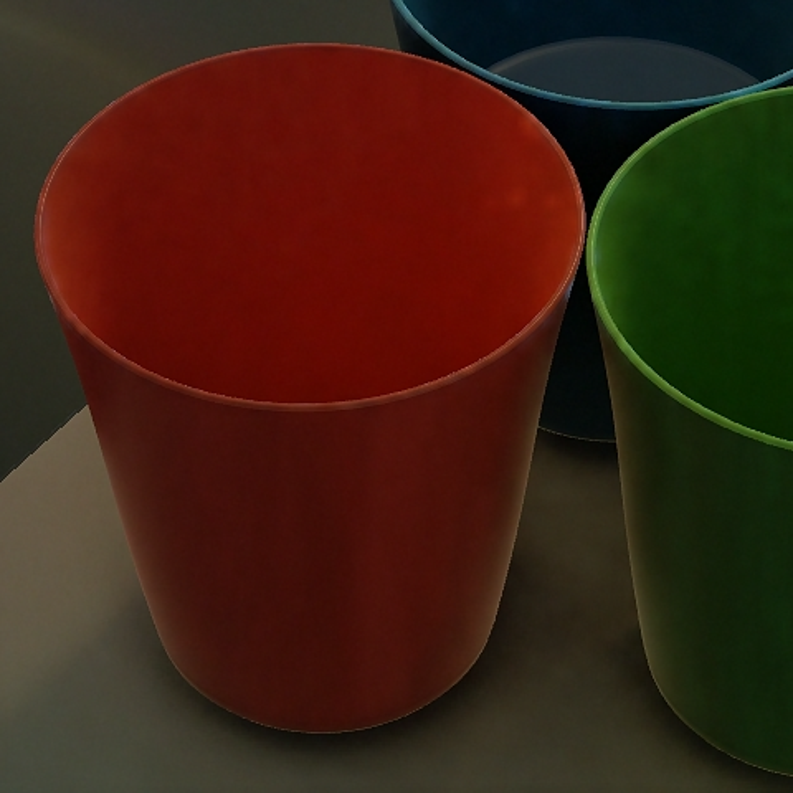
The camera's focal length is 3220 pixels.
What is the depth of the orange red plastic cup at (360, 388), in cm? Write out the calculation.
True size ≈ 10.1 cm
Opposite edges: (252, 48), (455, 683)
Size in the image = √((455 − 252)² + (683 − 48)²) = 667 px
Distance from the camera = focal length × true size ÷ size in the image = 3220 × 10.1 ÷ 667 = 48.8 cm
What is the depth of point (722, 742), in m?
0.490
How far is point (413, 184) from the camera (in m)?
0.492
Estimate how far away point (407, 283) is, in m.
0.503
